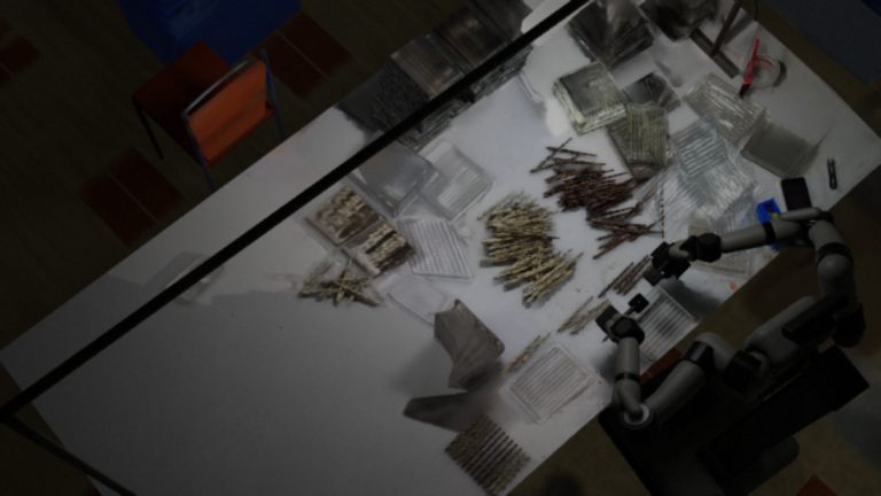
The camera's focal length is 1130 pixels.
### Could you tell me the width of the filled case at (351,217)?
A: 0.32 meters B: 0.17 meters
B

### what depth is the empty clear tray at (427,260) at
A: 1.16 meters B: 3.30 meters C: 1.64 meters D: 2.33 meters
B

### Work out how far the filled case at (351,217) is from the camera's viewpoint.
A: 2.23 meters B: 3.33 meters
B

